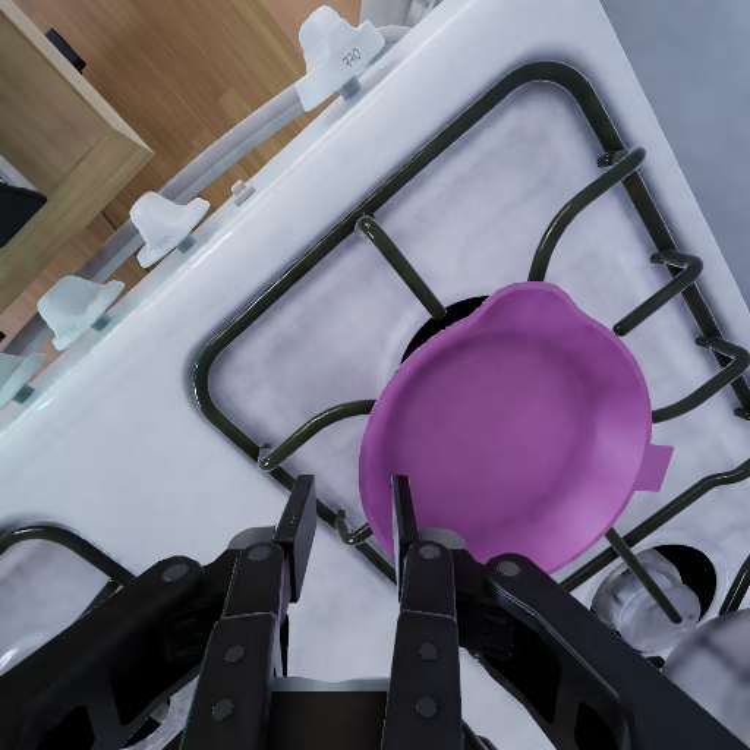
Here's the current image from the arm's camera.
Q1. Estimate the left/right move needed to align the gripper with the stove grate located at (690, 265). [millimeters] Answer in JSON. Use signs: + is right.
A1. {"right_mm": 149}

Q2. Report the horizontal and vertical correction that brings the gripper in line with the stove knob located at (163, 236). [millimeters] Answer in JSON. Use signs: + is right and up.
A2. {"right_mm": -104, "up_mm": 100}

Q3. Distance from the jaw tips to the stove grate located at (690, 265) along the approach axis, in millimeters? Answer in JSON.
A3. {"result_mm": 51}

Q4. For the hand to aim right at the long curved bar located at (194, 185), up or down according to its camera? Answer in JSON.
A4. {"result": "up"}

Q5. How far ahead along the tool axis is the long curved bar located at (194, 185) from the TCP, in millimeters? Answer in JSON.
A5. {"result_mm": 202}

